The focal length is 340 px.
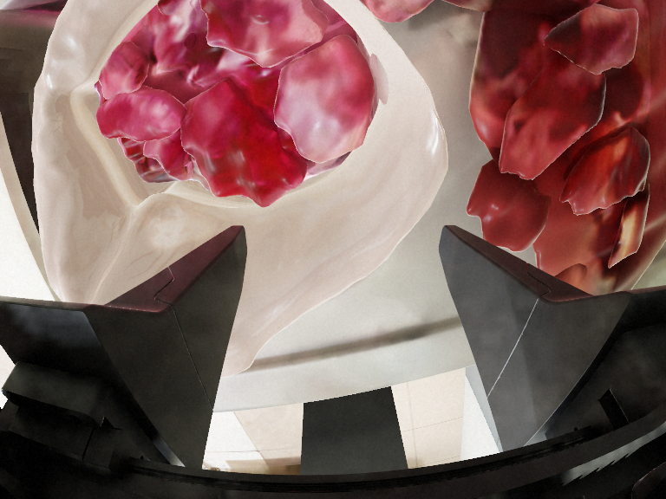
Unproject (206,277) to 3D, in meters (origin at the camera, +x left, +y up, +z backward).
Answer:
(0.029, -0.007, -0.076)

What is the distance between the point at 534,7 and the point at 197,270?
0.203 metres

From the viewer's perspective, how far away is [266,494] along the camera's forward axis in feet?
0.100

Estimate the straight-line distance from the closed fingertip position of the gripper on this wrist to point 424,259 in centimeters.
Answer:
14.3

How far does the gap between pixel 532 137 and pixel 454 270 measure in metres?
0.109

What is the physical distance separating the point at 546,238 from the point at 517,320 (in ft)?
0.543

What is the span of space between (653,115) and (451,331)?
9.34 inches

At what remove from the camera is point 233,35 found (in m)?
0.185

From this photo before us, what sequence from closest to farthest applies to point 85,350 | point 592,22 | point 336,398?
point 85,350 → point 592,22 → point 336,398

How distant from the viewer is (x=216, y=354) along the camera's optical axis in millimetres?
83

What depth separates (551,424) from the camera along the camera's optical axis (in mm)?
61

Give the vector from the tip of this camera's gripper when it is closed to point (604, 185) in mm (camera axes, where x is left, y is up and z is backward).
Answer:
(-156, 34, -43)

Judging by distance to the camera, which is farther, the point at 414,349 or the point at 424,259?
the point at 414,349

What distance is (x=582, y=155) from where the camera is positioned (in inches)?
6.66

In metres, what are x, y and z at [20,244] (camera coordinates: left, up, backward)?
(0.260, 0.004, -0.203)

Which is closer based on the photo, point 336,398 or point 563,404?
point 563,404

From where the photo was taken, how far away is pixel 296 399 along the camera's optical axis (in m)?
0.284

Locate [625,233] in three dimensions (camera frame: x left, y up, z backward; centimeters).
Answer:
(-19.6, 1.1, -17.2)

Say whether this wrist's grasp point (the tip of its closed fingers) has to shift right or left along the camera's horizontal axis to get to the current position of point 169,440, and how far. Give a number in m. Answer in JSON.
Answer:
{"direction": "left", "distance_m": 0.037}

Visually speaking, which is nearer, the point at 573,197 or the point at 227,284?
the point at 227,284

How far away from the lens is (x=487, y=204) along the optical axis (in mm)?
163

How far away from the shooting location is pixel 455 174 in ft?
0.710

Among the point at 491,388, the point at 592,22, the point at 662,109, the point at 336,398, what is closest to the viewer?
the point at 491,388

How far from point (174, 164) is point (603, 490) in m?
0.292

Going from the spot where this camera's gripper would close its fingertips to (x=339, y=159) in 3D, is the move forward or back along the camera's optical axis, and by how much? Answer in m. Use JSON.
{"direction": "forward", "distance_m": 0.147}

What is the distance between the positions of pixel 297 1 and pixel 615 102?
21.9cm

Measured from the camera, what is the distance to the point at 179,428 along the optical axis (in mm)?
61
